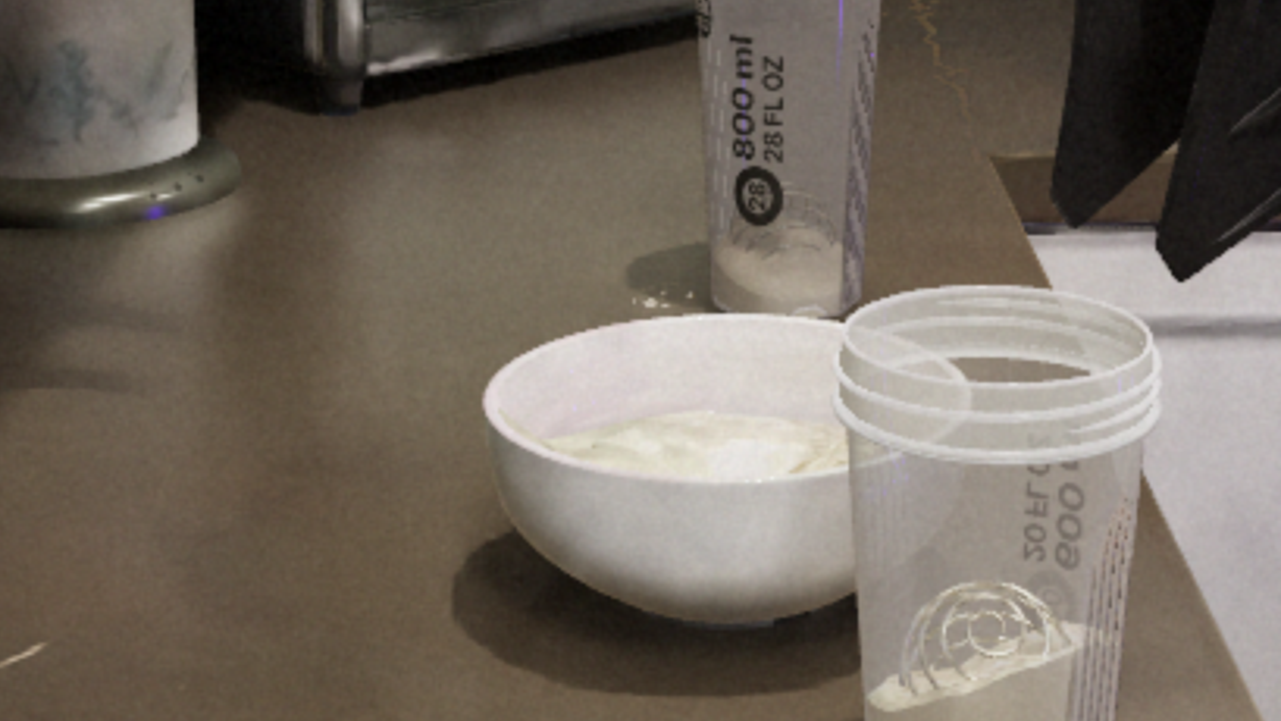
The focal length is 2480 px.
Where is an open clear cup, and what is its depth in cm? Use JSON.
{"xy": [1016, 678], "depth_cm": 67.9}
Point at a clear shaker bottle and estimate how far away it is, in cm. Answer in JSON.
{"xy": [756, 26], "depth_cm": 109.8}
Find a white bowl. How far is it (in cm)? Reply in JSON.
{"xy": [718, 562], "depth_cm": 76.7}
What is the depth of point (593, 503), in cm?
77.2
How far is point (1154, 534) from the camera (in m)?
0.896
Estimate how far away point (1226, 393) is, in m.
1.485
